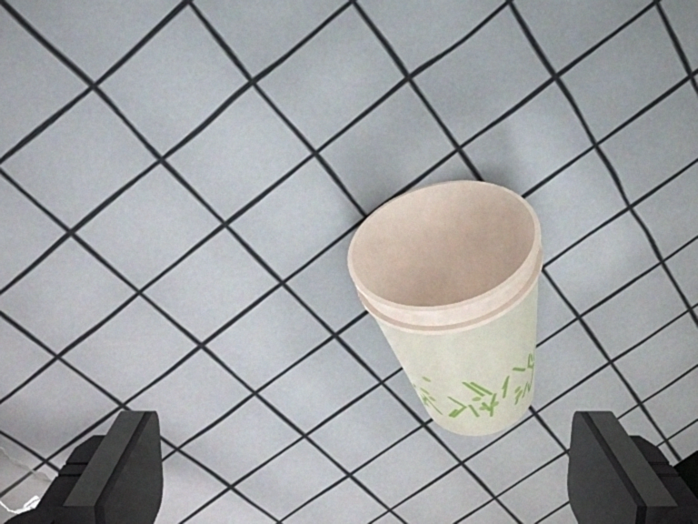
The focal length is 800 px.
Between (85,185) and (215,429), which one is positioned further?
(215,429)

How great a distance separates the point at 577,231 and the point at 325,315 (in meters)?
0.119

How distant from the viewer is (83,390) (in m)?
0.353

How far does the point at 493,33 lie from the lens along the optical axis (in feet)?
0.992

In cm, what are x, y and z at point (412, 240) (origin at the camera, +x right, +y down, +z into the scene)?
(2.7, -0.9, 34.0)

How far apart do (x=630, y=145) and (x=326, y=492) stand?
227 millimetres

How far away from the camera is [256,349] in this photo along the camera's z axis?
358mm

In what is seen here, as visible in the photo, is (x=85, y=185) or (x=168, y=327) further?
(x=168, y=327)

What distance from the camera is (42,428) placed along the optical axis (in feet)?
1.180

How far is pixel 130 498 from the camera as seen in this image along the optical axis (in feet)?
0.469

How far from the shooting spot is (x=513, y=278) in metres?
0.277

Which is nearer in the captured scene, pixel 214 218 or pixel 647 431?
pixel 214 218

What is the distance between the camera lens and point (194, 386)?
1.190ft

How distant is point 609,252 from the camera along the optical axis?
1.199 ft

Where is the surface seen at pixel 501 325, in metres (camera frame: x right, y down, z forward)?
(0.055, 0.023, 0.289)

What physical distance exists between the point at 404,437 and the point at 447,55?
0.195 m
